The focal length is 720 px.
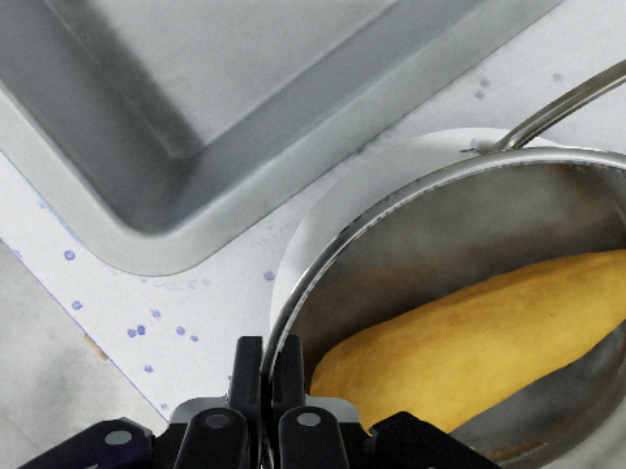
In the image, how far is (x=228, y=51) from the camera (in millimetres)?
277

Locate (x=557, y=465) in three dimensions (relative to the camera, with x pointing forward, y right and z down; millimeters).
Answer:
(235, 79, 75)

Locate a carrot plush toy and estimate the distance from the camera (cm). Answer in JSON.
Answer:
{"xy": [507, 327], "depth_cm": 20.3}

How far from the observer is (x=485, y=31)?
0.211 metres

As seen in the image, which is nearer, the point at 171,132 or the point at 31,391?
the point at 171,132

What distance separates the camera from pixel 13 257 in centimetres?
82.9

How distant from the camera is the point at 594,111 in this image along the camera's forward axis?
22.1 centimetres

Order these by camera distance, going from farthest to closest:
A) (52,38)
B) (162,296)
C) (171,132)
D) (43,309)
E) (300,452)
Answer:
1. (43,309)
2. (171,132)
3. (52,38)
4. (162,296)
5. (300,452)

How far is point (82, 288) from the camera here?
0.773ft

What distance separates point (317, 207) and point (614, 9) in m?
0.104

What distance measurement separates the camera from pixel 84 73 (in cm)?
26.4

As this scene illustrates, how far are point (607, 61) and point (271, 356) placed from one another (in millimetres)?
135

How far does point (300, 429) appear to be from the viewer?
139mm

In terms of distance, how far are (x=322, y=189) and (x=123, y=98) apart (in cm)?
10.2

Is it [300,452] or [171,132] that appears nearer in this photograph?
[300,452]

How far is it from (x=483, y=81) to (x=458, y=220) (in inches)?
1.68

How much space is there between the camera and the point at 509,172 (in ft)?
0.722

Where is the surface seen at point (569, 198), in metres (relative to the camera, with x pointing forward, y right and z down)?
(0.224, 0.079, -0.011)
